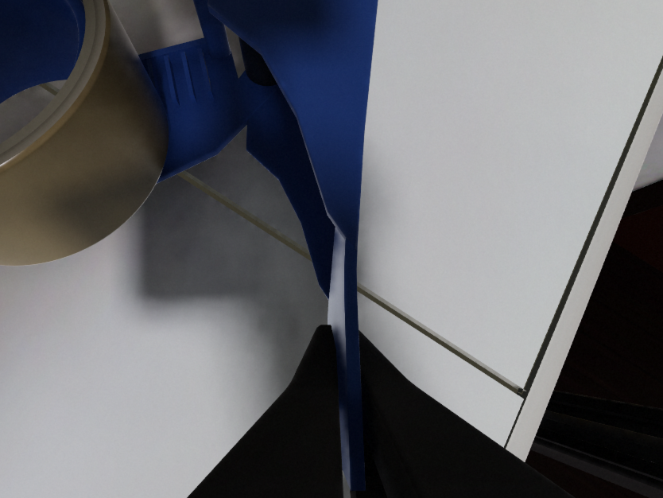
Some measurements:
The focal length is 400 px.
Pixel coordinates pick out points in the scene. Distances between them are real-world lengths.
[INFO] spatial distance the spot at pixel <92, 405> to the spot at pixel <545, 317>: 8.2 inches
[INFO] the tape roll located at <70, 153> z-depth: 3.6 inches
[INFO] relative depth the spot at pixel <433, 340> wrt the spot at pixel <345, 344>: 4.8 inches
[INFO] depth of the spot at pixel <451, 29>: 9.1 inches
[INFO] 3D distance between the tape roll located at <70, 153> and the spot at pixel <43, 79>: 3.3 inches
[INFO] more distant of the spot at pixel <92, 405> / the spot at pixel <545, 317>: The spot at pixel <545, 317>
